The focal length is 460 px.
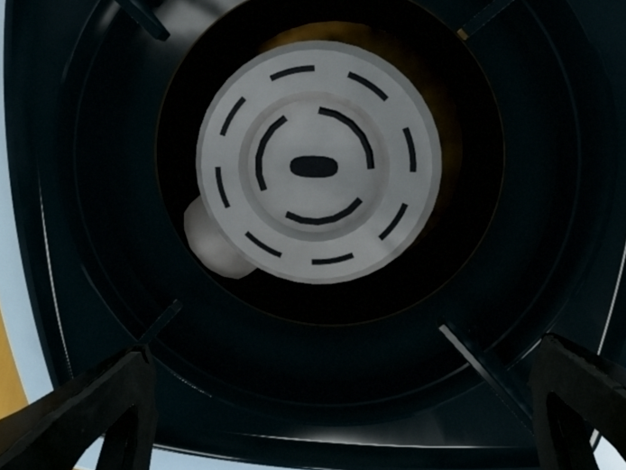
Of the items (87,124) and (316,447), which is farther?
(316,447)

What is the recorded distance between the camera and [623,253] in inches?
4.71

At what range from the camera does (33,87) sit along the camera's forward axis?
13.0 cm

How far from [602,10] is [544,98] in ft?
0.111

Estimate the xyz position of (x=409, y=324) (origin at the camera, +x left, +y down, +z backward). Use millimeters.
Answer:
(-32, 30, -150)

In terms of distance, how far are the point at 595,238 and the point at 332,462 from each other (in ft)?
0.380

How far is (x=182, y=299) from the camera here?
0.156 meters

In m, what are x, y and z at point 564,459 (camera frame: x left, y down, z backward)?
(-0.052, 0.046, -0.076)

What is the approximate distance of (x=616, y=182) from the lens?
0.116 m

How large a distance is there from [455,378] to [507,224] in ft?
0.175

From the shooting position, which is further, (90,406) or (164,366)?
(164,366)

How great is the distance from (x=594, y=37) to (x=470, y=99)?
5.8 cm

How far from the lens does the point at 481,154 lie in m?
0.165

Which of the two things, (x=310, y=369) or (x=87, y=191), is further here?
(x=310, y=369)

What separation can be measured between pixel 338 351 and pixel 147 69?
0.115 metres

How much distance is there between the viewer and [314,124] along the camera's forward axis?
0.118 m

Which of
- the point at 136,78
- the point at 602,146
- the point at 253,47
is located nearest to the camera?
the point at 602,146

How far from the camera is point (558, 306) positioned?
0.126m

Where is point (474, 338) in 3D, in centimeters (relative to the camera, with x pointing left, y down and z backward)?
(-4.7, 3.0, -12.6)

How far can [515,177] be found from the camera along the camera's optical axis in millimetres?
133

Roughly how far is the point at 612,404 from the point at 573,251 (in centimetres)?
7.5

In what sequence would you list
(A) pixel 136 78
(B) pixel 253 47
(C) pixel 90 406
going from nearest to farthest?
(C) pixel 90 406, (A) pixel 136 78, (B) pixel 253 47

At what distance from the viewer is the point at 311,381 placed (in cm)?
14.0
